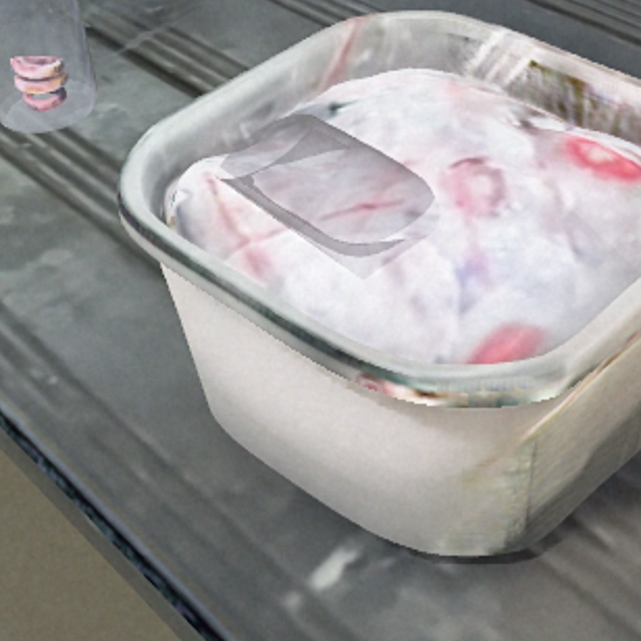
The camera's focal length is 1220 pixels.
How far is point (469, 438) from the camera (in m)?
0.29
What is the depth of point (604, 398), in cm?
31.2
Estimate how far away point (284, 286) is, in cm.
31.8
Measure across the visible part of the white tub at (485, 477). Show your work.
Real size ≈ 15.5 cm
Edges: (306, 492), (506, 29)
Size in the image = √((506 − 306)² + (492 − 29)²) = 504 px
